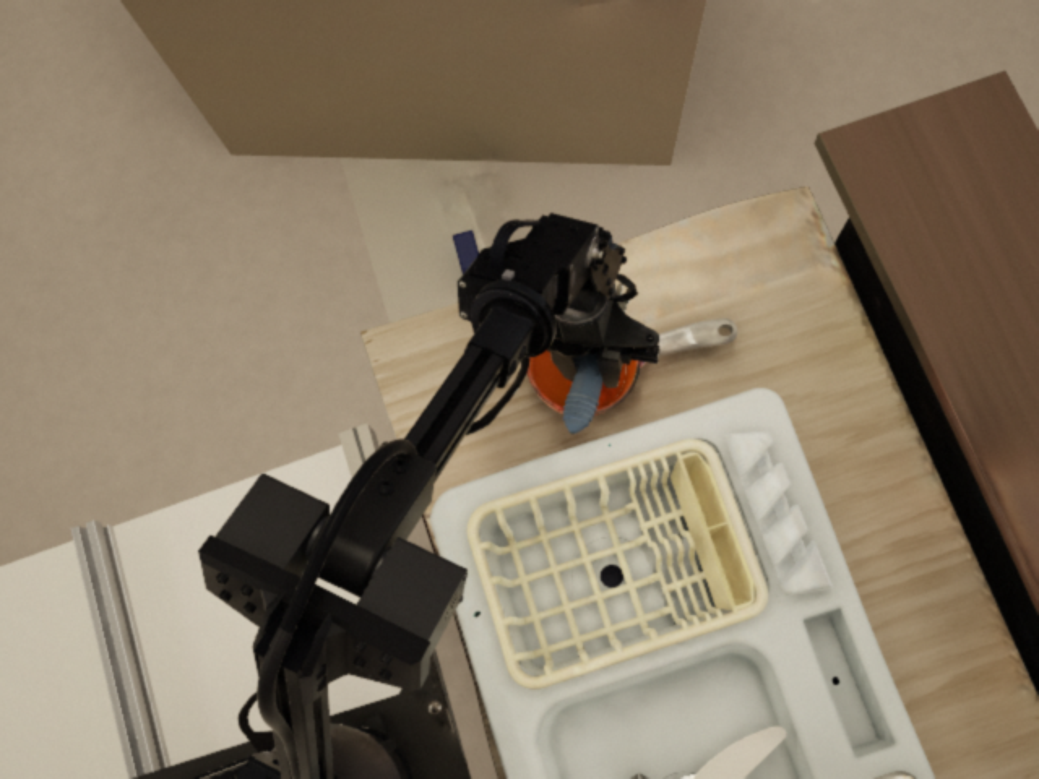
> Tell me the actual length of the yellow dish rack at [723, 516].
186 mm or so.
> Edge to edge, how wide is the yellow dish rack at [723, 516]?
133 mm wide.
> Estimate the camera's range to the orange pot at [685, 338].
Depth: 824 mm.
